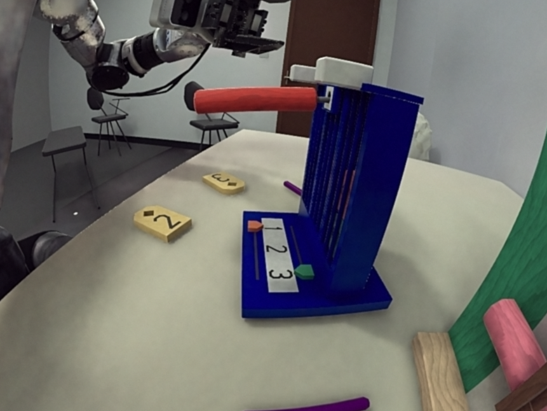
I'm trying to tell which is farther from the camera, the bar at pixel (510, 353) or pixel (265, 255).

pixel (265, 255)

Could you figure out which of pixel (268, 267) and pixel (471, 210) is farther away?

pixel (471, 210)

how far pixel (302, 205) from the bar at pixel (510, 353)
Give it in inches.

~8.0 inches

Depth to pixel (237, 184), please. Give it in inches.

~12.9 inches

